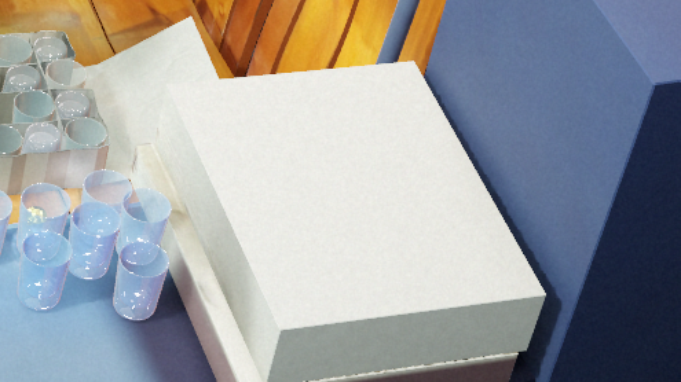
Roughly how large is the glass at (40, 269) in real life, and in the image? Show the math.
True size ≈ 7.6 cm
Endpoints: (30, 309), (51, 232)
Apparent size = √((51 − 30)² + (309 − 232)²) = 80 px
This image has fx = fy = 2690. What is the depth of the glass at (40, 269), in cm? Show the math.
Depth = focal length × true size ÷ apparent size = 2690 × 7.6 ÷ 80 = 255.6 cm
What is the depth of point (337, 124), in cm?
269.8
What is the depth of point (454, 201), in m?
2.638
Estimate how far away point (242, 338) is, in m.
2.549
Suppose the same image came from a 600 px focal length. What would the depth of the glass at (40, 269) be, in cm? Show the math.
Depth = focal length × true size ÷ apparent size = 600 × 7.6 ÷ 80 = 57.0 cm
